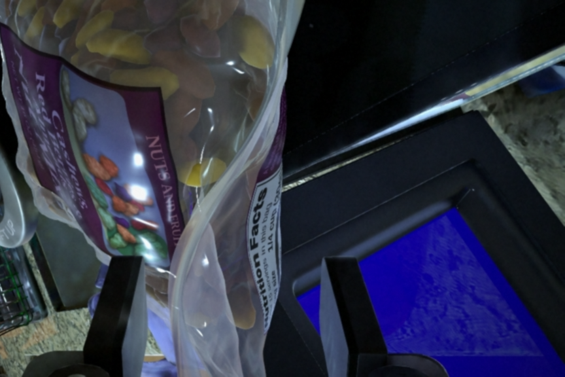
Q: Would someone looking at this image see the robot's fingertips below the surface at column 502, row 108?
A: yes
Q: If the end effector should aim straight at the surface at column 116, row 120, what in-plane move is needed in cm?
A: 3 cm left, 3 cm up
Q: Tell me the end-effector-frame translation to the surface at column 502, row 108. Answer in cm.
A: 19 cm right, 6 cm down, 32 cm forward
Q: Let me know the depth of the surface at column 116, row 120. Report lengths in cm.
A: roughly 19 cm
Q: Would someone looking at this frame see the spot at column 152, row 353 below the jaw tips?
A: yes
